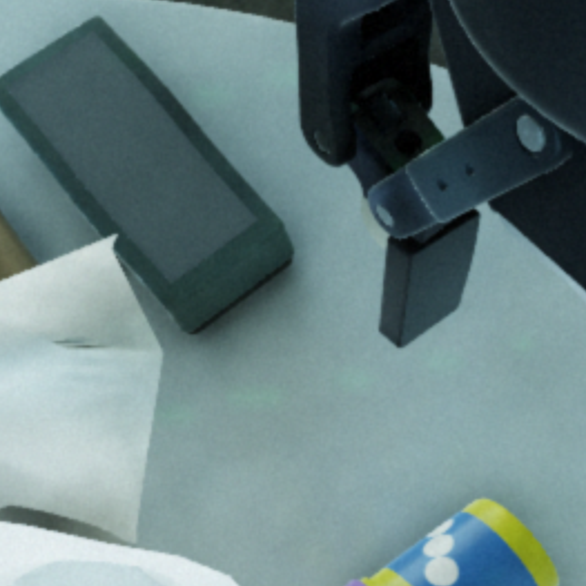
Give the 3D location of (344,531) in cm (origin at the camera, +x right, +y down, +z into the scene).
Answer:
(1.8, 8.2, 32.5)

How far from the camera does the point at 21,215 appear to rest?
0.41 m

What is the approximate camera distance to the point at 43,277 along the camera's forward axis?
12.8cm

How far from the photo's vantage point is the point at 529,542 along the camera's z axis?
27.3cm

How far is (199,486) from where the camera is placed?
1.124 ft

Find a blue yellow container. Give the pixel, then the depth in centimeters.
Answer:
(480, 555), 27.2 centimeters

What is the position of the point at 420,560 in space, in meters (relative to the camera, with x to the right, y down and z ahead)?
(0.037, 0.079, 0.277)

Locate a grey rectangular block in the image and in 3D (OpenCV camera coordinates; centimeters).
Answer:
(114,114), at (-6.3, -6.4, 37.8)

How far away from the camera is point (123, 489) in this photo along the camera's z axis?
0.14 metres

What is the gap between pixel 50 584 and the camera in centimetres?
17.2

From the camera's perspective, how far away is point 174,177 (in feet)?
1.19

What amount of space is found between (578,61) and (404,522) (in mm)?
248

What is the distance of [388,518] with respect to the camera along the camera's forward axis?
0.32 metres

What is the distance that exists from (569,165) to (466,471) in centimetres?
19.8
